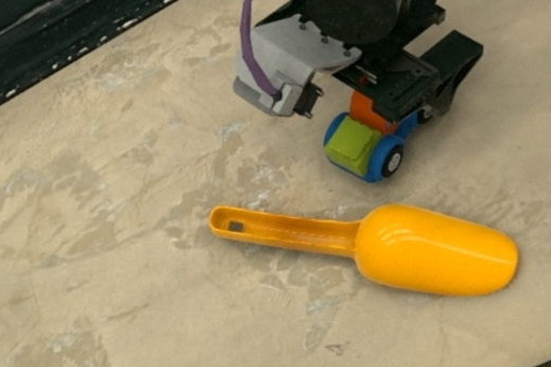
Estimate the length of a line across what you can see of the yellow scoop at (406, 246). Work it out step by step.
Physical size ≈ 18.7 cm
Endpoints: (269, 212), (513, 274)
Size in pixels = √((513 - 269)² + (274 - 212)²) = 252 px
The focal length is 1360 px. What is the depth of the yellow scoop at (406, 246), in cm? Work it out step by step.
Depth = focal length · physical size / size in pixels = 1360 · 18.7 / 252 = 100.9 cm
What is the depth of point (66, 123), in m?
1.126
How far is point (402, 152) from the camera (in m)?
1.025
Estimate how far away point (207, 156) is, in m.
1.078
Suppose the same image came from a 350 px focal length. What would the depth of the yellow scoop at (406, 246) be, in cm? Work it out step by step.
Depth = focal length · physical size / size in pixels = 350 · 18.7 / 252 = 26.0 cm
